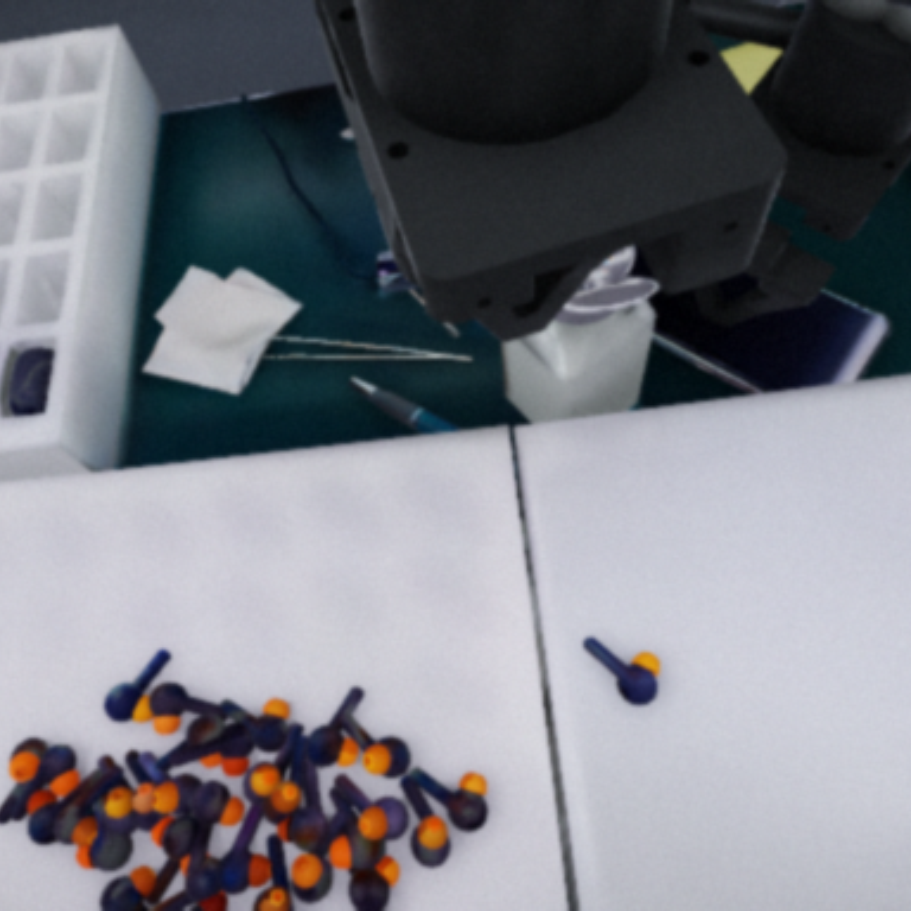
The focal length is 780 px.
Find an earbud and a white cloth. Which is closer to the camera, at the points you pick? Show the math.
Earbud: at (278, 893), depth ≈ 29.5 cm
White cloth: at (212, 333), depth ≈ 49.1 cm
Depths: 29.5 < 49.1
Closer: earbud
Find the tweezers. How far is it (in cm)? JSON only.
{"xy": [378, 359], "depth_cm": 46.6}
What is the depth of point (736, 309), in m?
0.367
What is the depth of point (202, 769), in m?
0.331
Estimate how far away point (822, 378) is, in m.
0.421
